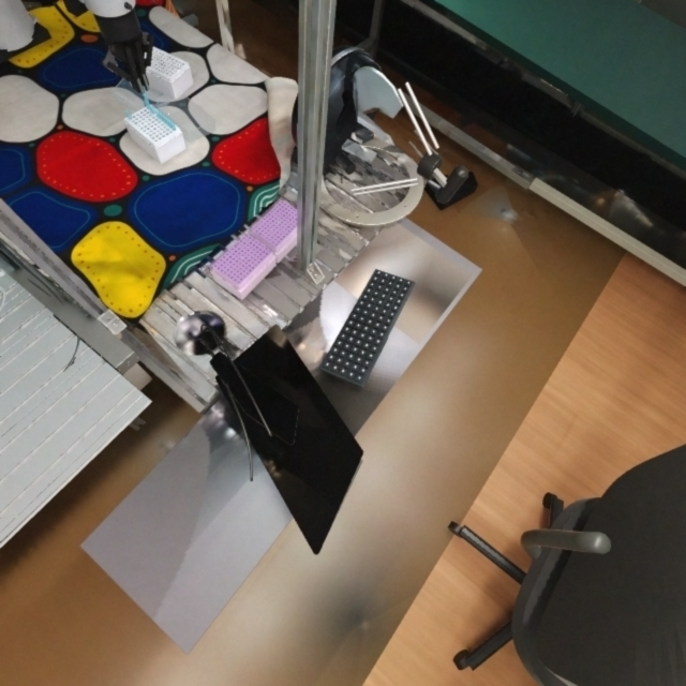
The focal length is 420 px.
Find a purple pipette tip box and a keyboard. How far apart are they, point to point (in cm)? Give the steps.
Purple pipette tip box: at (282, 227), depth ≈ 93.2 cm
Keyboard: at (369, 310), depth ≈ 94.0 cm
Difference in the image plane ≈ 26.3 cm
Depth difference = 94.0 - 93.2 = 0.8 cm
Total distance = sqrt(difference in the image plane^2 + depth difference^2) = sqrt(26.3^2 + 0.8^2) = 26.3 cm
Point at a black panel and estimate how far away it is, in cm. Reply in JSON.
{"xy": [283, 424], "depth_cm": 78.6}
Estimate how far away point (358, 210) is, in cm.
105.0
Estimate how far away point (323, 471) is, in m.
0.780
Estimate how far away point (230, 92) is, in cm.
116.7
